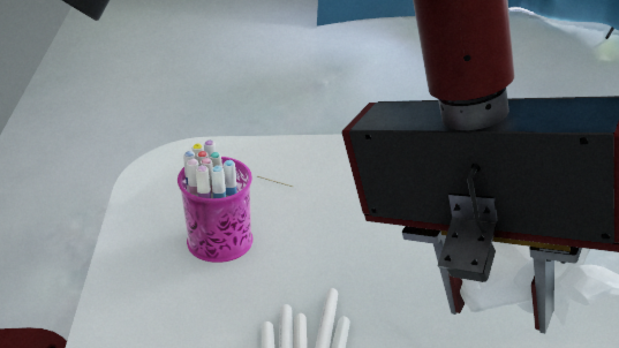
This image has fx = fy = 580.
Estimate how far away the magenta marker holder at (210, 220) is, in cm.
67.7
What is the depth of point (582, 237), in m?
0.321
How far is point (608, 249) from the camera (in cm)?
31.6
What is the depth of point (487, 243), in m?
0.341
